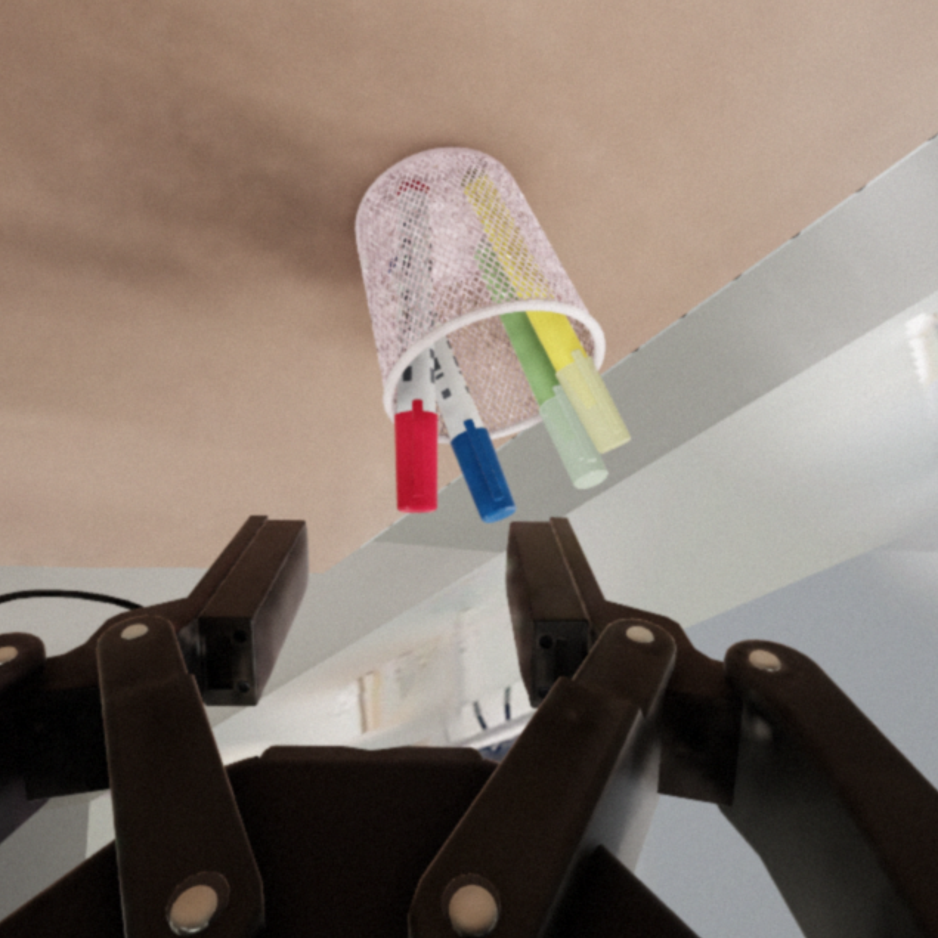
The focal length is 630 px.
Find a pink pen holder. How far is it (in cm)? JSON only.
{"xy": [432, 161], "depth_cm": 26.8}
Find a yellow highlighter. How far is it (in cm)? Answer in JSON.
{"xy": [579, 368], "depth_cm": 24.3}
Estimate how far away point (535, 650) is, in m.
0.119
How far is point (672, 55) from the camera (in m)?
0.258
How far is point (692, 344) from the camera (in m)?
1.858
